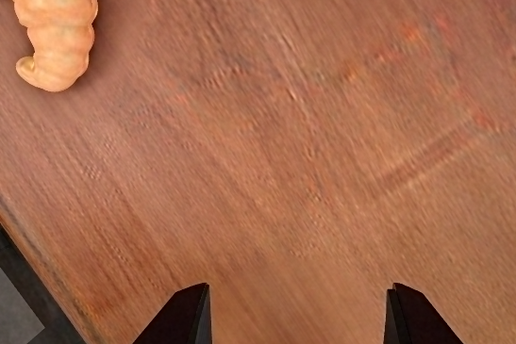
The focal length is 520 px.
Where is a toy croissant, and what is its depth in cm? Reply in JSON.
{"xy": [64, 50], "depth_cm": 21.8}
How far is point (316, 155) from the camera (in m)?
0.23
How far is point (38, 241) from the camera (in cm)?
24.9
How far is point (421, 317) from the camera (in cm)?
14.3
